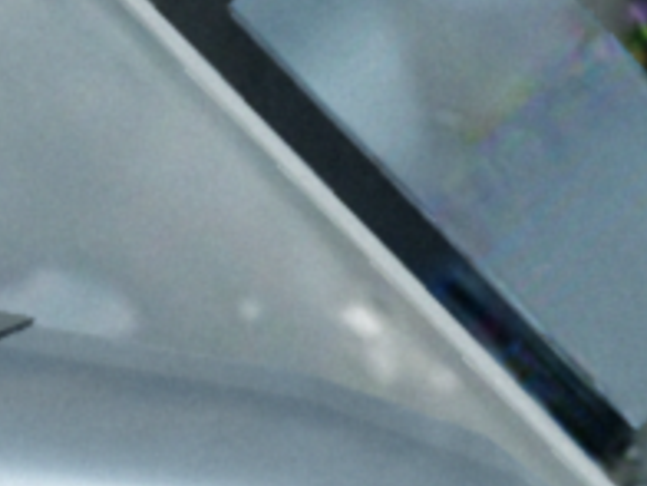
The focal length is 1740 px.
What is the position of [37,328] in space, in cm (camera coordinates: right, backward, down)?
(-1.8, -10.8, 0.5)

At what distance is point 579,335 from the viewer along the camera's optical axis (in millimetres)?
400

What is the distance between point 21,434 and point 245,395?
0.042 feet

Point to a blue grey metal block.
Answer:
[638,279]

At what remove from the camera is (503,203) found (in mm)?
398

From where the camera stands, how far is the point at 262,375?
0.341 ft

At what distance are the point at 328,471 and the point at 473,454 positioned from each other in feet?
0.040

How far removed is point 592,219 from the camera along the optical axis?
0.400m

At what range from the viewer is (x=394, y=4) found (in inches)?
15.57

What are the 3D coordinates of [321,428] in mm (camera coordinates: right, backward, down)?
(0, -91, 10)

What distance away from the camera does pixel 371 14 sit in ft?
1.296

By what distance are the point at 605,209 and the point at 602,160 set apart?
1.1cm

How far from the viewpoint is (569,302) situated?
1.312ft

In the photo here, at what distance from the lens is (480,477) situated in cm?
9.1

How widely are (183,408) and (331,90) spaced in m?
0.308
